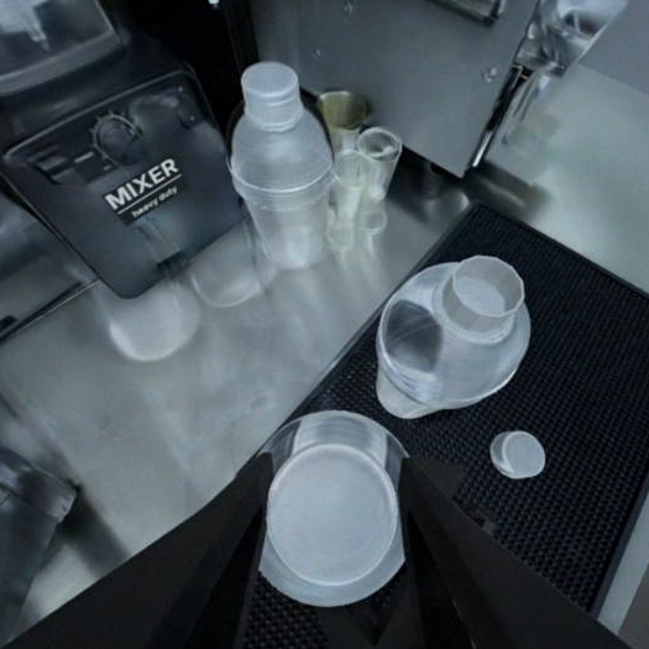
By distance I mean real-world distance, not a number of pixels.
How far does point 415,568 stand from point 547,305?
15.23 inches

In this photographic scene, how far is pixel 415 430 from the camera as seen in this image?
12.51 inches

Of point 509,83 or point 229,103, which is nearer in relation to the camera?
point 509,83

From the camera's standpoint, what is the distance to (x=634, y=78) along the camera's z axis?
1.894 ft

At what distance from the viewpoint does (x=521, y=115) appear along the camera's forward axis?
453 millimetres

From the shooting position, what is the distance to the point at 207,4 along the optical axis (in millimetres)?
371

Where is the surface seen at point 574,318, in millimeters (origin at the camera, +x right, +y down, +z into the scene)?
(288, -4, 363)

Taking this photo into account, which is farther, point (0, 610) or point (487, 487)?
point (487, 487)

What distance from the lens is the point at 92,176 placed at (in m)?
0.298

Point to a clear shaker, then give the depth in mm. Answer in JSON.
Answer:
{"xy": [292, 184], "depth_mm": 288}

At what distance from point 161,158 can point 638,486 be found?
1.774 ft

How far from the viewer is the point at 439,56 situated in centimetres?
33.1

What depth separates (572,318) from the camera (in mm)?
363

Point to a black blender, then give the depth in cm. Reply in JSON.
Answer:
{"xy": [61, 146], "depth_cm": 27.4}

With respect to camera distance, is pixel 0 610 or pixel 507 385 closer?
pixel 0 610

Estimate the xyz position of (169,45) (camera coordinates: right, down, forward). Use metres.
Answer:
(-0.154, -0.283, 0.370)

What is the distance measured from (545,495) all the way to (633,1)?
102.1cm

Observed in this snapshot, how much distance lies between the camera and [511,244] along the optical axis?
41.2cm

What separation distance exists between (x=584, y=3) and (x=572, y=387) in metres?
0.408
